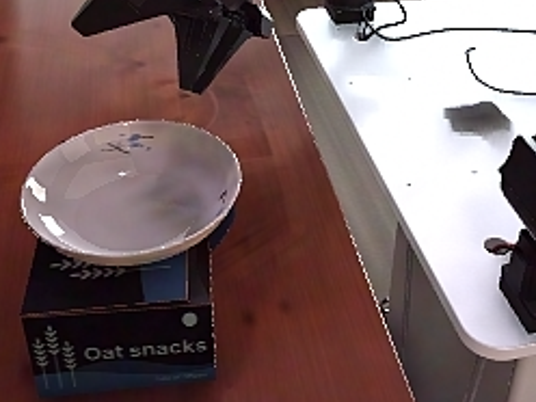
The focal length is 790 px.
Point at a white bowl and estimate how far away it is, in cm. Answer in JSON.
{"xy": [178, 171], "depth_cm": 71.1}
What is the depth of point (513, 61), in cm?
111.0
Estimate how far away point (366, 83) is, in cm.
104.3
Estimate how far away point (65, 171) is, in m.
0.69
